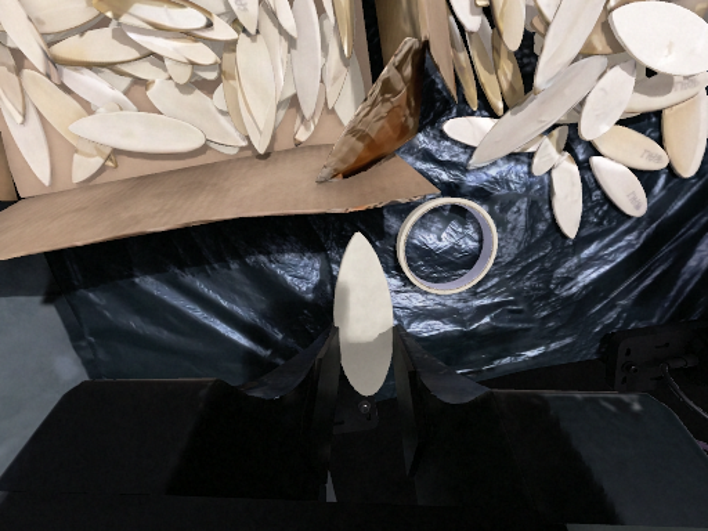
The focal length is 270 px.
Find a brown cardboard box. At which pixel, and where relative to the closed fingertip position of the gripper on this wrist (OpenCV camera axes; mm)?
(180, 188), offset (-138, -89, 62)

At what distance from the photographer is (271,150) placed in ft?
0.784

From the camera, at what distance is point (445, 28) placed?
0.617ft

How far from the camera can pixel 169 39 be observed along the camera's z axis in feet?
0.640

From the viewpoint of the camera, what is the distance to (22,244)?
0.171 meters

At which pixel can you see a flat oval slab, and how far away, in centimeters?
(174, 103), 22.2 centimeters

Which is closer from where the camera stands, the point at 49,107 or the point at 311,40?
the point at 311,40

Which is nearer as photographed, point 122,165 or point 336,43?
point 336,43

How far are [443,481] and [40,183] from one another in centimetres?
37.9

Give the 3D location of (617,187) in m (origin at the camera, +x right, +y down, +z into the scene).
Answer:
(0.247, -0.073, 0.250)

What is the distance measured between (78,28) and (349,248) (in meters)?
0.292

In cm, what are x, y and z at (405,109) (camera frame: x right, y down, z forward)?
(3.2, -9.6, 16.5)

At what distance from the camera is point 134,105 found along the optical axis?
0.750 ft

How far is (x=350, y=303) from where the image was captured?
0.135 meters

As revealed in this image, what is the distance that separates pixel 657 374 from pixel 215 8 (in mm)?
534

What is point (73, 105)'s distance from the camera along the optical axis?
0.224m

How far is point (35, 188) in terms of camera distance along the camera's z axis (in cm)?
24.5

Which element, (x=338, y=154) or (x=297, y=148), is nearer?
(x=338, y=154)

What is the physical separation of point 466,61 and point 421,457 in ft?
0.910
